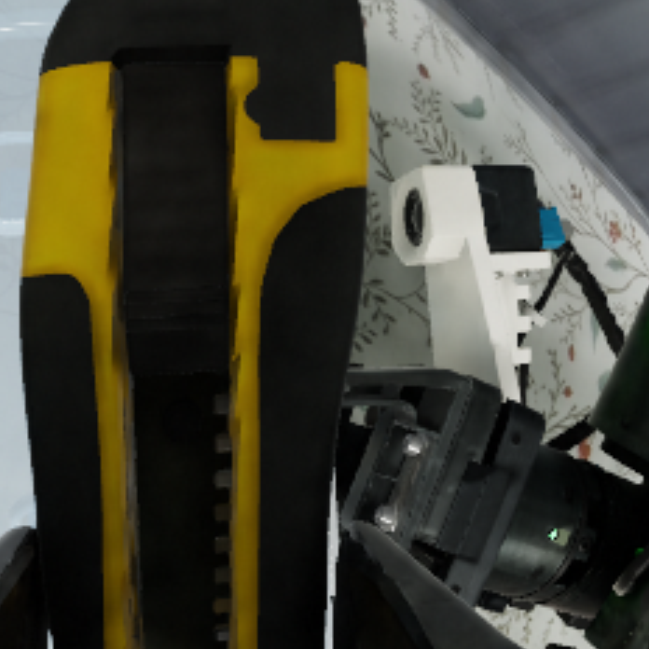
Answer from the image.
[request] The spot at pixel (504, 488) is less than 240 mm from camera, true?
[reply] Yes
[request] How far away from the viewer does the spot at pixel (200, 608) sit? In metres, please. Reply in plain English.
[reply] In this image, the depth of the spot at pixel (200, 608) is roughly 0.077 m.
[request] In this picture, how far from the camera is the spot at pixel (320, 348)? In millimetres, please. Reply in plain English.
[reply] Along the camera's viewing axis, the spot at pixel (320, 348) is 74 mm out.
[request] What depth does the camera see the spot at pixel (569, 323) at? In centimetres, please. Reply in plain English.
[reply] Seen from the camera, the spot at pixel (569, 323) lies at a depth of 41.8 cm.
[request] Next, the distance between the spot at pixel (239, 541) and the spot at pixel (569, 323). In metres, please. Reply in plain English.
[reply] The vector from the spot at pixel (239, 541) to the spot at pixel (569, 323) has a length of 0.381 m.
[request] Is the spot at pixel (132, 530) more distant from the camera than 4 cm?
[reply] Yes
